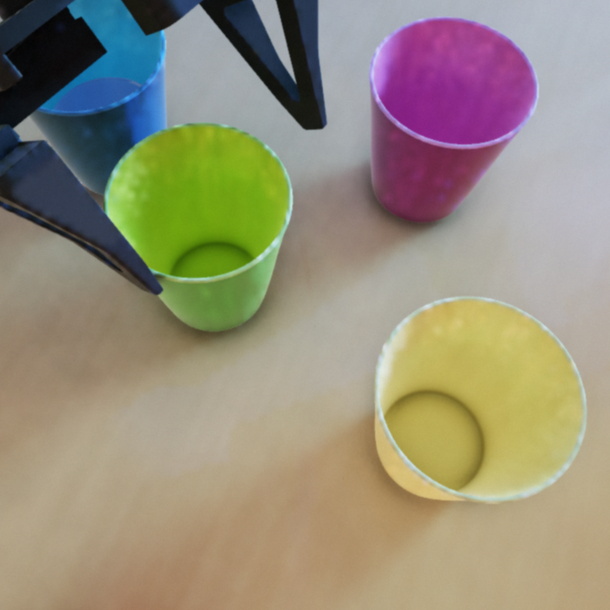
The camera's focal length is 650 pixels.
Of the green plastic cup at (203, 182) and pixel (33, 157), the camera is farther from the green plastic cup at (203, 182).
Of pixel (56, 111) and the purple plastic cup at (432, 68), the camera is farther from the purple plastic cup at (432, 68).
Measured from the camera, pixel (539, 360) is 25.6 cm away.
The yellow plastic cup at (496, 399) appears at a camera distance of 29.3 cm.
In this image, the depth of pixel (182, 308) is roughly 29.1 cm.
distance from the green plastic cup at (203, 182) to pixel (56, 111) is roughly 7.0 cm
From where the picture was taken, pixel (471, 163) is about 29.5 cm away.
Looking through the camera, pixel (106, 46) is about 33.4 cm away.
